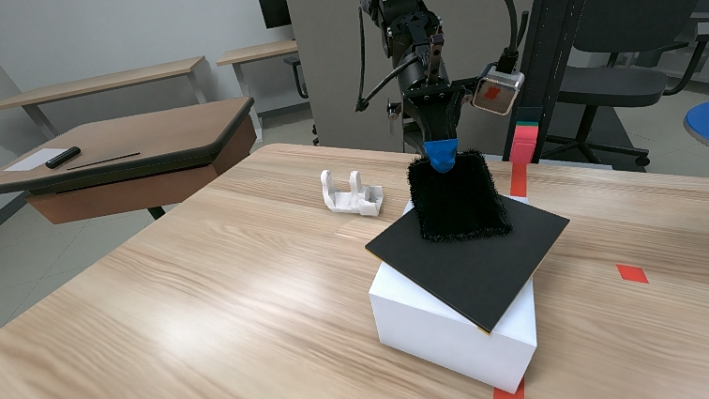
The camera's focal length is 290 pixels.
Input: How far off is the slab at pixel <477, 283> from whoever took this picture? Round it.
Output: 21 cm
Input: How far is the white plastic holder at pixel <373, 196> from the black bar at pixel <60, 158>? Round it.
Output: 89 cm
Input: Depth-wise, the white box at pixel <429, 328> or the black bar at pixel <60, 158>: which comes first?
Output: The white box
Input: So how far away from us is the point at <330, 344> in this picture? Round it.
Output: 27 cm
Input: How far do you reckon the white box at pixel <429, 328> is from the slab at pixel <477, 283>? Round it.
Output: 5 cm
